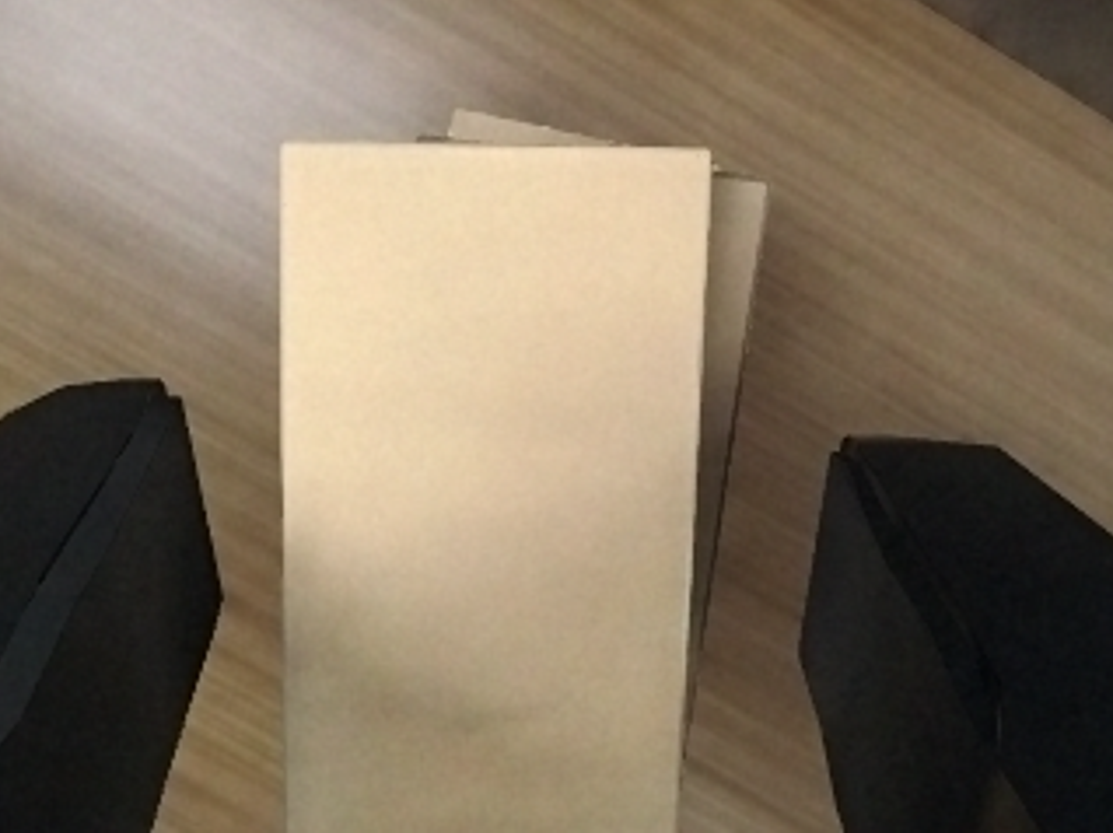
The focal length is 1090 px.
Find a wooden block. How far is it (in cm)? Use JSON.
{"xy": [558, 579], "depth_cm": 7.8}
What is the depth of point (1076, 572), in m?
0.060
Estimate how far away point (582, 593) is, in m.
0.078
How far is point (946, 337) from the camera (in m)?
0.135
